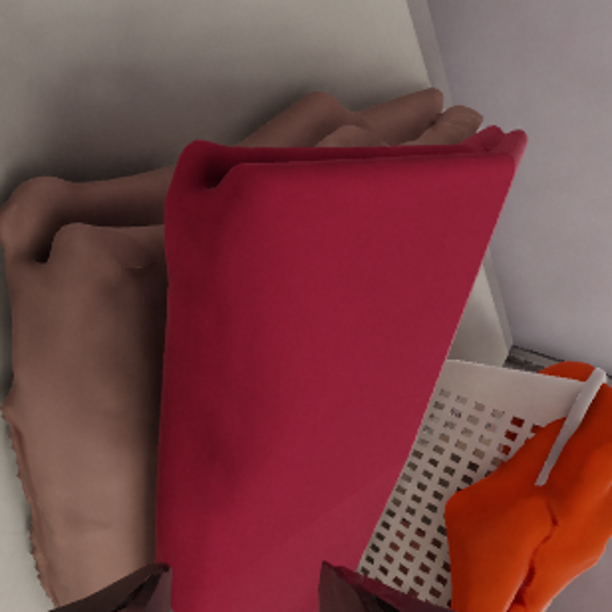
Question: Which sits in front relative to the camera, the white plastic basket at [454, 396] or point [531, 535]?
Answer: point [531, 535]

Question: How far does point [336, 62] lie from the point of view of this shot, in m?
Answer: 0.23 metres

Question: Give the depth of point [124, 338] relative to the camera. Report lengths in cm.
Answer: 13 centimetres

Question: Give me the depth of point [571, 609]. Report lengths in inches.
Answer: 24 inches

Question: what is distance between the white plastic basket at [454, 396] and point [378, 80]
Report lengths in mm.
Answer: 255 millimetres

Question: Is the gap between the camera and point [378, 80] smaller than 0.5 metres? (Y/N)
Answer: Y

